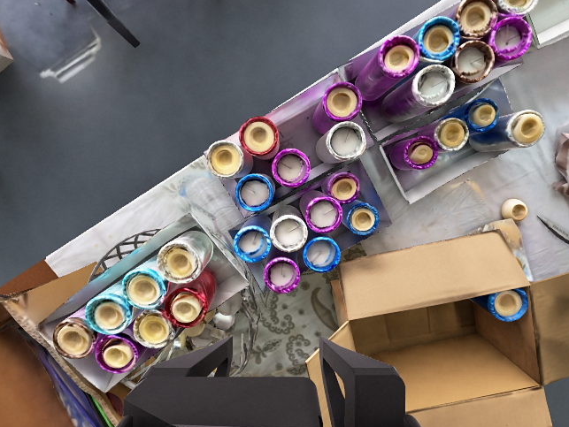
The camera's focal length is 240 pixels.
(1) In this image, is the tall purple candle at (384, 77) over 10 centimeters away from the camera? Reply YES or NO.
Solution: YES
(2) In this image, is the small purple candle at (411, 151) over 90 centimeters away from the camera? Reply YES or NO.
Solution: NO
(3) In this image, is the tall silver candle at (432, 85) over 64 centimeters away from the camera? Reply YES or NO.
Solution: NO
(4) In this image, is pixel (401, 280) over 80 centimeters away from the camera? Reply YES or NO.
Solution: NO
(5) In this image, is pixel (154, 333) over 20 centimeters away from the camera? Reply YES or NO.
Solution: YES
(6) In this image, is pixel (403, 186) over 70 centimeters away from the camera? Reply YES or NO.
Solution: NO
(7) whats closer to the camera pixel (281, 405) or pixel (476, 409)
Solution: pixel (281, 405)
